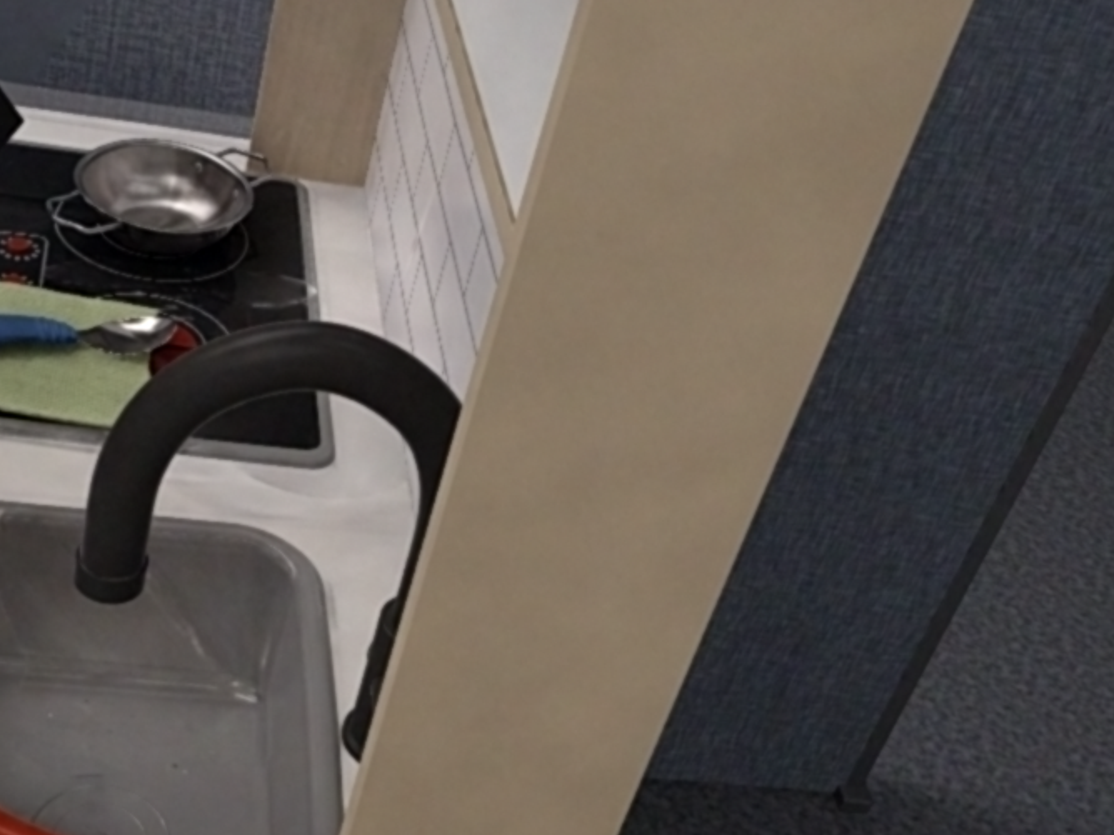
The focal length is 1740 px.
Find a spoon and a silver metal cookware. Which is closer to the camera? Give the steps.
Spoon: pixel (132, 340), depth ≈ 87.3 cm
Silver metal cookware: pixel (144, 210), depth ≈ 98.3 cm
Compare the depths: 87.3 < 98.3
Closer: spoon
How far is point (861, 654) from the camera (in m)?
1.525
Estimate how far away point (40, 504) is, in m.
0.772
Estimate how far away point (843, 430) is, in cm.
137.2
